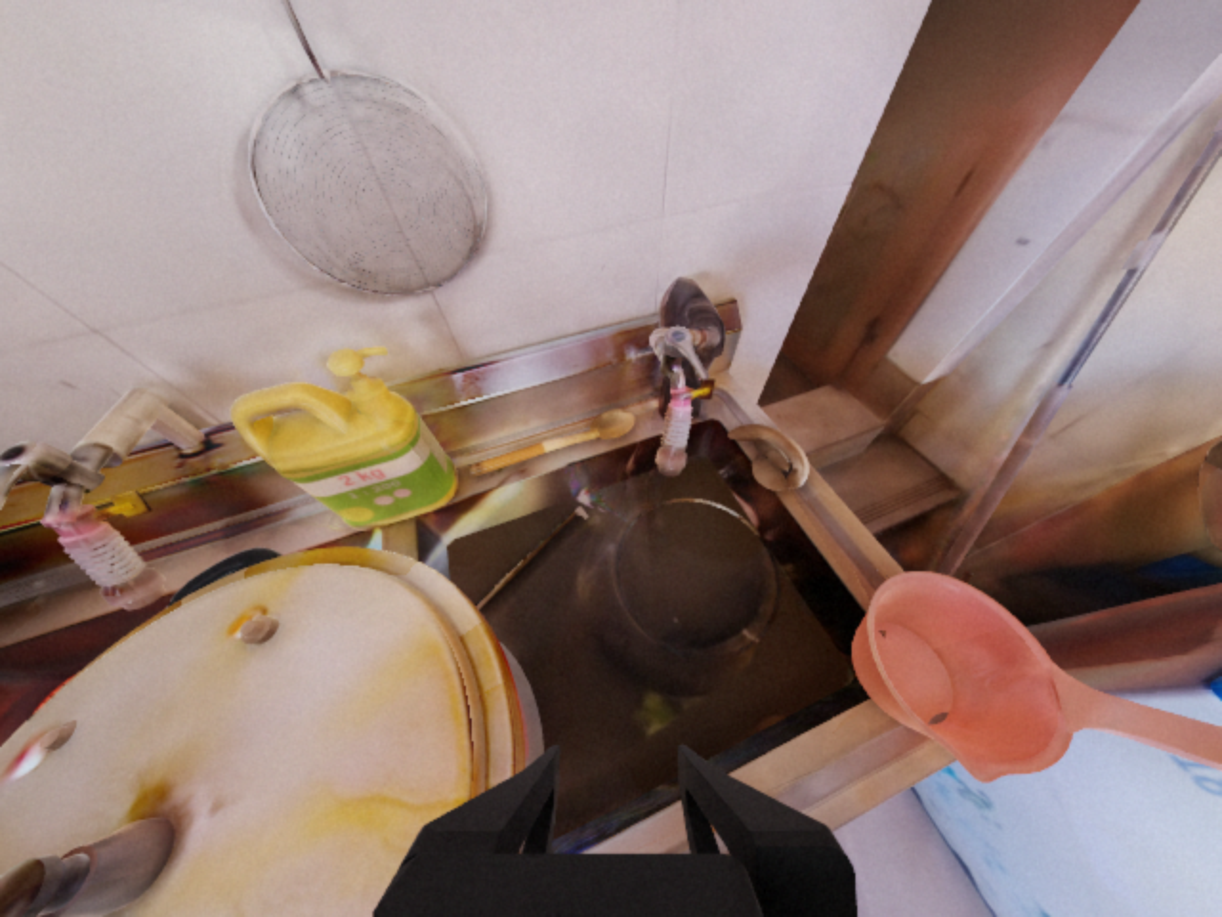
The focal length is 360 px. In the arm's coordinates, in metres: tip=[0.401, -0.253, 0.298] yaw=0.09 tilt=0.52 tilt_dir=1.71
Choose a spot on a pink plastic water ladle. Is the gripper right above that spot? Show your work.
Pink plastic water ladle: pixel (974, 681)
Going straight down, the gripper lands at: (621, 731)
Error right in the image: about 0.356 m
Error up in the image: about 0.045 m
Image right, in the arm's axes = (cos(yaw), sin(yaw)) = (cos(0.09), sin(0.09)) = (0.996, 0.090)
Image up, in the arm's axes = (-sin(yaw), cos(yaw)) = (-0.090, 0.996)
Move = error right * image right + error up * image up = 0.356 * (0.996, 0.090) + 0.045 * (-0.090, 0.996) = (0.351, 0.077) m
New position = tip + move = (0.401, -0.253) + (0.351, 0.077) = (0.752, -0.176) m
Distance to move = sqrt(0.351^2 + 0.077^2) = 0.359 m
Lined up (within 0.02 m)? 0.359 >= 0.02, so no
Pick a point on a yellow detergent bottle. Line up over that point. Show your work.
Yellow detergent bottle: pixel (361, 480)
Going straight down, the gripper lands at: (621, 731)
Error right in the image: about -0.305 m
Error up in the image: about 0.240 m
Image right, in the arm's axes = (cos(yaw), sin(yaw)) = (cos(0.09), sin(0.09)) = (0.996, 0.090)
Image up, in the arm's axes = (-sin(yaw), cos(yaw)) = (-0.090, 0.996)
Move = error right * image right + error up * image up = -0.305 * (0.996, 0.090) + 0.240 * (-0.090, 0.996) = (-0.325, 0.212) m
New position = tip + move = (0.401, -0.253) + (-0.325, 0.212) = (0.076, -0.041) m
Distance to move = sqrt((-0.325)^2 + 0.212^2) = 0.388 m
Lined up before the move (within 0.02 m)? 0.388 >= 0.02, so no
